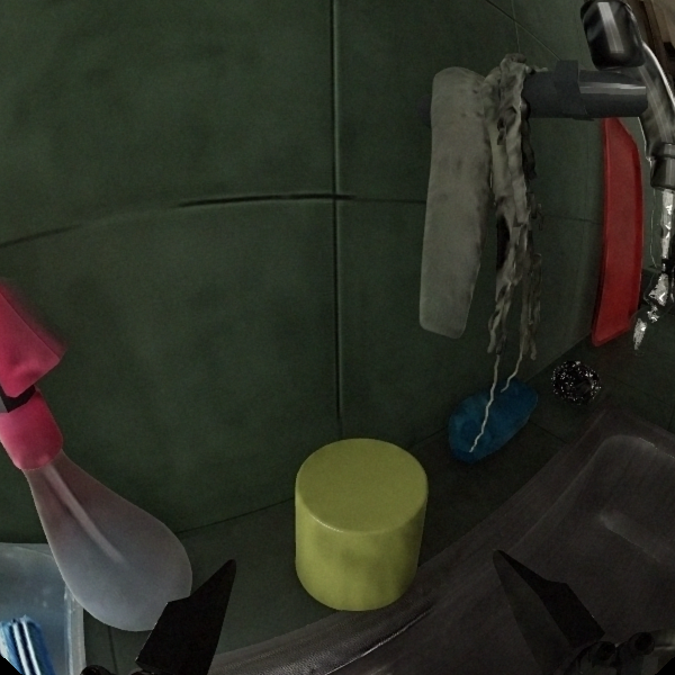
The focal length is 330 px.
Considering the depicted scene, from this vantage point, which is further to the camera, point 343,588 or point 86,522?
point 343,588

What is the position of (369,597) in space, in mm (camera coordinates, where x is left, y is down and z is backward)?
(-18, 146, -143)

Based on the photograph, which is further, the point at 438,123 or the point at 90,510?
the point at 438,123

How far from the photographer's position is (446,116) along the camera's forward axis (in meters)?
0.14

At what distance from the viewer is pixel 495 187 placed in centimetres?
14.1

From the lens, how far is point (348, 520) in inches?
5.07

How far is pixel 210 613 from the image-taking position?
72mm

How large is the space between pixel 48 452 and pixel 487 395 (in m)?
0.35

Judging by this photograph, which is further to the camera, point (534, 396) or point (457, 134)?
point (534, 396)

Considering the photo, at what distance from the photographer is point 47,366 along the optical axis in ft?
0.27

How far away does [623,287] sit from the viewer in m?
0.48

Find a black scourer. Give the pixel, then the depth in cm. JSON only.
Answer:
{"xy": [566, 380], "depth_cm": 32.1}

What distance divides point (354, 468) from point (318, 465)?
1.9 centimetres

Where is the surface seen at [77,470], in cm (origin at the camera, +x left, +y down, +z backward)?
(12.1, 6.4, -11.1)

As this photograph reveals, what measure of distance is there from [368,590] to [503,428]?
0.18 metres

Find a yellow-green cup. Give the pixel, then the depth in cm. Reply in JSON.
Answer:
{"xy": [354, 522], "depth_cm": 12.8}

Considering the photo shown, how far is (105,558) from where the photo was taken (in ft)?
0.34

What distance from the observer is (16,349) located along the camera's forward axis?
0.244 feet

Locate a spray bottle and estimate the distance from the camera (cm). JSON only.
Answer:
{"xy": [143, 559], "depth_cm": 12.1}

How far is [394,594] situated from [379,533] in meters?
0.08

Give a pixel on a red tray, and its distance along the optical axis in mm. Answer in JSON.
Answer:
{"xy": [609, 325], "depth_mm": 481}

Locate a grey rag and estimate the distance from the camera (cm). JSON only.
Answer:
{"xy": [459, 138], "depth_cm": 13.5}
